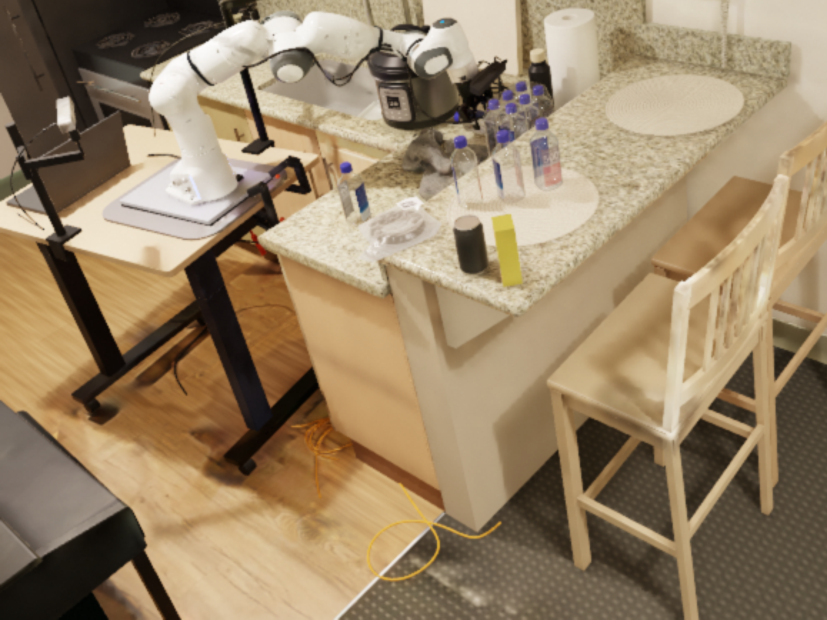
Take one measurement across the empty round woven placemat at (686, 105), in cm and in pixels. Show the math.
Physical size ~ 36.7 cm
Edge pixels: (607, 105), (744, 105)
Size in pixels = 744 - 607 = 137 px
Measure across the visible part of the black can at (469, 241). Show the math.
Physical size ~ 13.0 cm
Edge pixels: (465, 215), (476, 274)
Size in pixels = sqrt((476 - 465)**2 + (274 - 215)**2) = 60 px
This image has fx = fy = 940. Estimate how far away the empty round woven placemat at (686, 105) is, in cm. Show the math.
Depth = focal length * physical size / size in pixels = 940 * 36.7 / 137 = 251.8 cm
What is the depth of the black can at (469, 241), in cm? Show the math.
Depth = focal length * physical size / size in pixels = 940 * 13.0 / 60 = 203.7 cm
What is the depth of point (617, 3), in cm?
284.5
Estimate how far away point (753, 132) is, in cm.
278.9
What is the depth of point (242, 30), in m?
2.466
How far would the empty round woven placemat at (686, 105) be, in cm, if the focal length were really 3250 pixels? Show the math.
Depth = focal length * physical size / size in pixels = 3250 * 36.7 / 137 = 870.6 cm
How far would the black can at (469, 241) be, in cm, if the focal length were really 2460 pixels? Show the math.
Depth = focal length * physical size / size in pixels = 2460 * 13.0 / 60 = 533.0 cm
